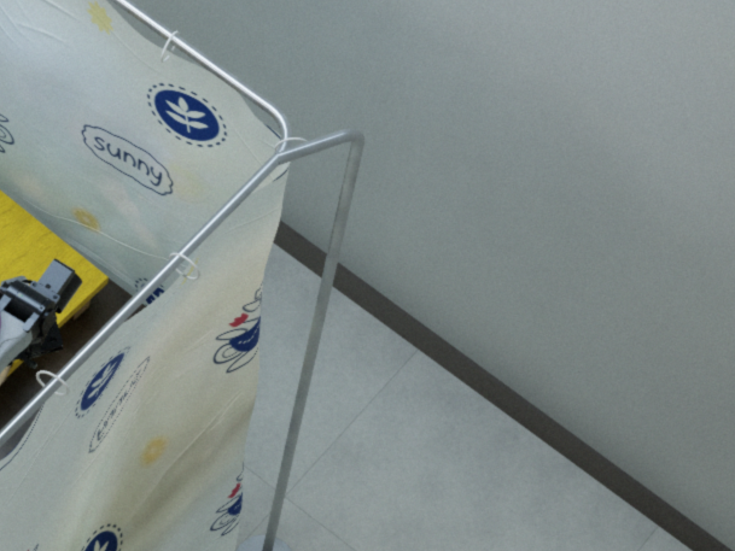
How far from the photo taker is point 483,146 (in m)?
4.86

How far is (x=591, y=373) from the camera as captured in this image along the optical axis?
5.16m

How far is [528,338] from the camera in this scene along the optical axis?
17.131 ft

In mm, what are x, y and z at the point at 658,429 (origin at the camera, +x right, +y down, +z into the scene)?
(550, 292, 5146)

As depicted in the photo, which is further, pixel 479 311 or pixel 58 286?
pixel 479 311

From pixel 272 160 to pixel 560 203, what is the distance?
1090mm

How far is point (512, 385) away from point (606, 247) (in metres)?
0.63

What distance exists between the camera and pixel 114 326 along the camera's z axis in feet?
12.09

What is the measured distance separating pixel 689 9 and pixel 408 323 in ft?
4.60

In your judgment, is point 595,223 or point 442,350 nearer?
point 595,223

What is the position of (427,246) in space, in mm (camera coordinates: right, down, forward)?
(116, -56, 5226)

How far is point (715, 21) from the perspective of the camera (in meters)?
4.21

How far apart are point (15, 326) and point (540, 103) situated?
1108mm

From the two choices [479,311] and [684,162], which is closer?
[684,162]

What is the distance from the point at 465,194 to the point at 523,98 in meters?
0.38

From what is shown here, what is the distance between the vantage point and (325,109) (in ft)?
16.80

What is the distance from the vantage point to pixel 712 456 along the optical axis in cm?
508.7

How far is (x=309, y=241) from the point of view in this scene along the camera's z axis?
216.98 inches

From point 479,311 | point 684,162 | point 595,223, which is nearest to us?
point 684,162

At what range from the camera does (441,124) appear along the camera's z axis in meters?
4.90

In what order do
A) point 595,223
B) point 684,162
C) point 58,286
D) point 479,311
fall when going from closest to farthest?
point 58,286
point 684,162
point 595,223
point 479,311

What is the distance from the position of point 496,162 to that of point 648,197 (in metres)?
0.34

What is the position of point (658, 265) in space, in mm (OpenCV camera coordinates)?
(509, -17, 4768)
